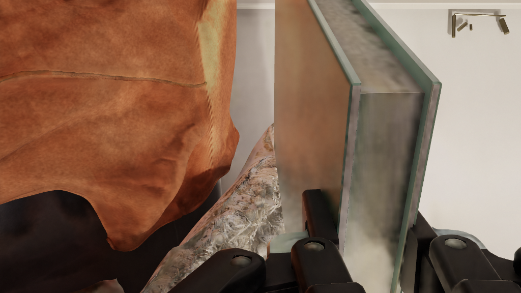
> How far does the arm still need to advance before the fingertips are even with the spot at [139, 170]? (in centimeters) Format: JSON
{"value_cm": 19.6}
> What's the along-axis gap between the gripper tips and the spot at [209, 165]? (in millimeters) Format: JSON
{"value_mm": 287}
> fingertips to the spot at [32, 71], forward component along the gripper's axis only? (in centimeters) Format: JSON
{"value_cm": 15.0}
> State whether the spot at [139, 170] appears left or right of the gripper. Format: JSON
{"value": "left"}
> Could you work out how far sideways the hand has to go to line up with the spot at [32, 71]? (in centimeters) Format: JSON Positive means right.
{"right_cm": -17.0}
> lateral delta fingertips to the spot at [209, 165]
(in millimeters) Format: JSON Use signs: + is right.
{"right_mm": -79}
